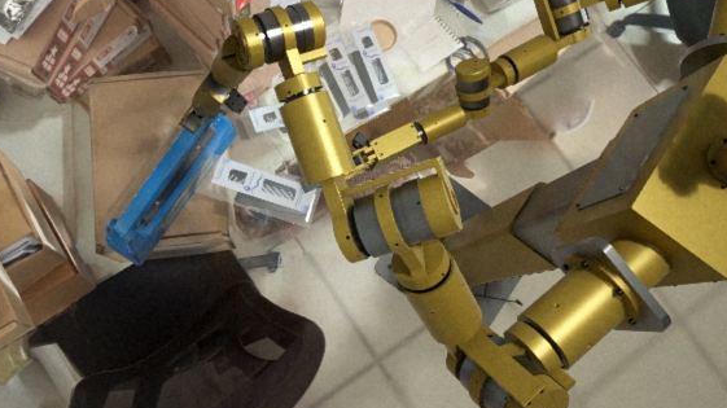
How wide does the hand have to open to take the comb packet near x=285, y=193?
7.8 centimeters

distance from camera to the comb packet near x=285, y=193?
114.6 centimeters

How long is the comb packet near x=285, y=193 at its longest point?
22.1 centimeters

